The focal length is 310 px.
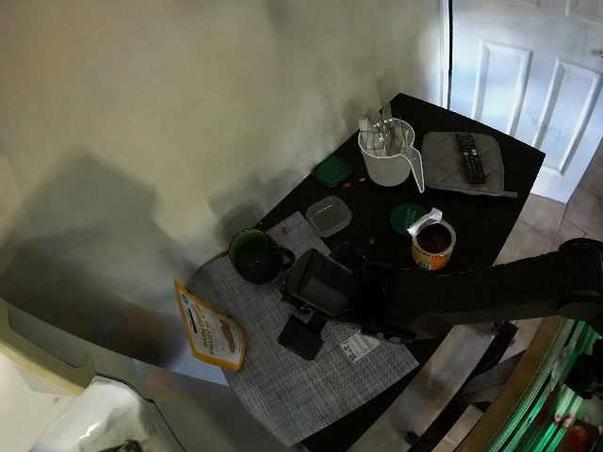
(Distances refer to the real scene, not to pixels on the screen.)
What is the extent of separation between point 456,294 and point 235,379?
1.585 ft

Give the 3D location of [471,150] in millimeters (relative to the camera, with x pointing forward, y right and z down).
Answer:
(670, 418, -187)

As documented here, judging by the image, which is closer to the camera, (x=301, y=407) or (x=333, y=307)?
(x=333, y=307)

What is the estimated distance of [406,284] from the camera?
0.30m

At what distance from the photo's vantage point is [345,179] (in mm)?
770

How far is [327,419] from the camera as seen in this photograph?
0.47m

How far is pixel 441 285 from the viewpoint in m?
0.26

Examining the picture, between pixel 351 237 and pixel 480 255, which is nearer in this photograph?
pixel 480 255

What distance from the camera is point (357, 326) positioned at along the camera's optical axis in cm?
31.2

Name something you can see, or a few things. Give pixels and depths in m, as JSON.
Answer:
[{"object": "small clear plastic container", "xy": [327, 216], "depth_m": 0.720}, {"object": "black remote", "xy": [463, 140], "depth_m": 0.692}, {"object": "orange can", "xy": [426, 222], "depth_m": 0.570}, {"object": "translucent jug", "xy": [389, 170], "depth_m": 0.656}]

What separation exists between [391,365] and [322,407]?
0.14 meters

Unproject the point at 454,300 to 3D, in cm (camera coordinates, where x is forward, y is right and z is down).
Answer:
(24.0, 13.2, 6.4)

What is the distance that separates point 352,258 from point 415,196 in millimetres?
308

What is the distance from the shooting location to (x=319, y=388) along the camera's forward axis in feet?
1.68

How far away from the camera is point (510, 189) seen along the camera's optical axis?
62.3 cm

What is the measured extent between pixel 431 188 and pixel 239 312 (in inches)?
20.48

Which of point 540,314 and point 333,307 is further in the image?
point 333,307

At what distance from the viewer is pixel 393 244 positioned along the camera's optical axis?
2.089ft
